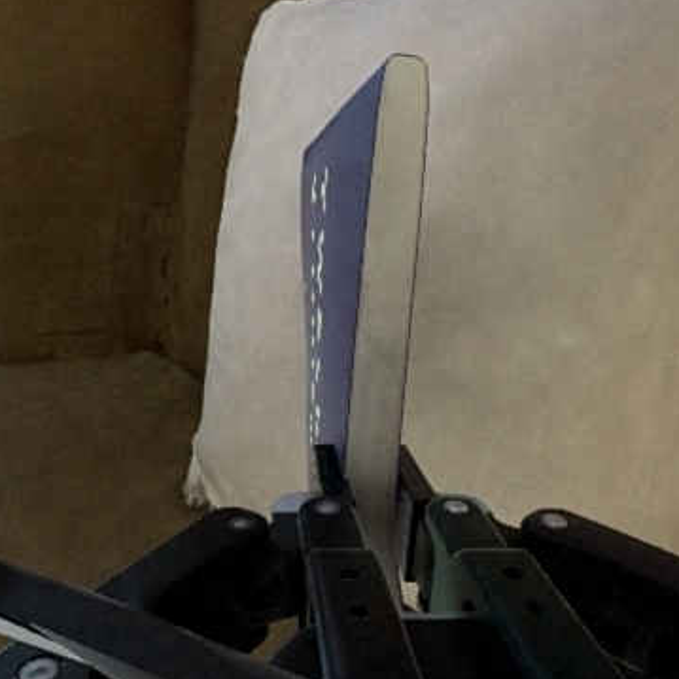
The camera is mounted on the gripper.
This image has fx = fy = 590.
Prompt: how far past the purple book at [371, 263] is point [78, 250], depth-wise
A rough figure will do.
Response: 59 cm

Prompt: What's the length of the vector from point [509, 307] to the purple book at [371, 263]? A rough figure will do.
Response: 21 cm

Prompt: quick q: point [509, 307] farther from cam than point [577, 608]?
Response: yep

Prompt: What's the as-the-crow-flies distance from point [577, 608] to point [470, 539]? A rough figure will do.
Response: 3 cm

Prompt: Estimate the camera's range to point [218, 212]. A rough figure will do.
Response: 69 cm

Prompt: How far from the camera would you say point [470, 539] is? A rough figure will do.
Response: 11 cm

